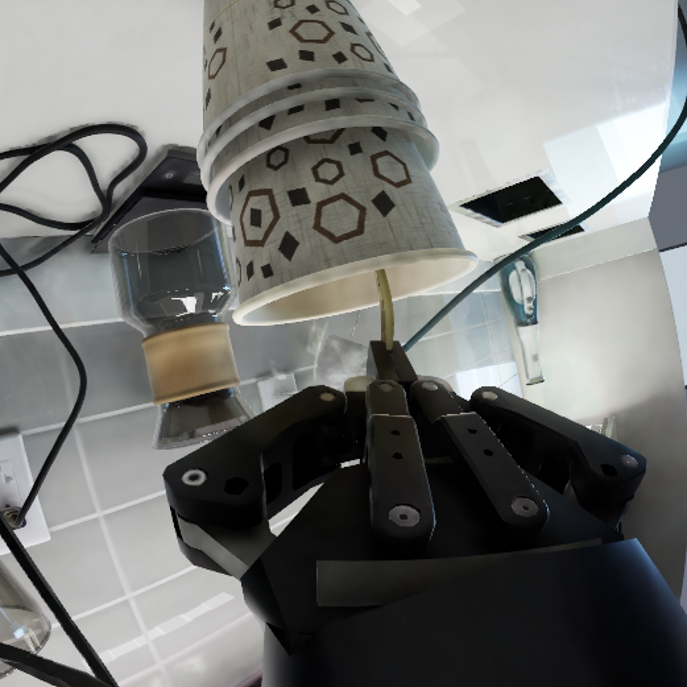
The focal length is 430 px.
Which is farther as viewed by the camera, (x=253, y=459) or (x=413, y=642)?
(x=253, y=459)

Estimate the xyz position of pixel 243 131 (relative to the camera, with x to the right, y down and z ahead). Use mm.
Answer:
(-30, -67, 120)

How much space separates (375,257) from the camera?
0.108 m

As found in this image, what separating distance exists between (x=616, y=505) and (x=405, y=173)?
0.111 metres

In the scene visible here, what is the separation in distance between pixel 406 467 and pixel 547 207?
2.938 feet

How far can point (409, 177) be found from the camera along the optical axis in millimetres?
122

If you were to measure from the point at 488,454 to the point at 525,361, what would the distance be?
54.28 inches

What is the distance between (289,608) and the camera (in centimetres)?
6.0

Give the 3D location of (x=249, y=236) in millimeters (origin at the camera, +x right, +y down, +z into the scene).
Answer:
(-28, -33, 124)

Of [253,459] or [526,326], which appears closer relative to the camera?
[253,459]

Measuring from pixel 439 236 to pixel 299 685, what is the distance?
0.371ft

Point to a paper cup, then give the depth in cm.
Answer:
(251,139), 11.8 cm

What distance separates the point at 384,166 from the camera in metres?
0.118

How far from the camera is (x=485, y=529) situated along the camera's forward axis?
0.257ft

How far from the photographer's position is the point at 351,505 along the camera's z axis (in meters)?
0.085

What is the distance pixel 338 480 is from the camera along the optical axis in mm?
93

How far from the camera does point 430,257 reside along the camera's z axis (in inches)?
4.42

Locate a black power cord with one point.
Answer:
[33,153]

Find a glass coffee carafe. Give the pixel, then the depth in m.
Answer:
(169, 285), 0.349 m

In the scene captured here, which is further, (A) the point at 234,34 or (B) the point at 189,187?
(B) the point at 189,187
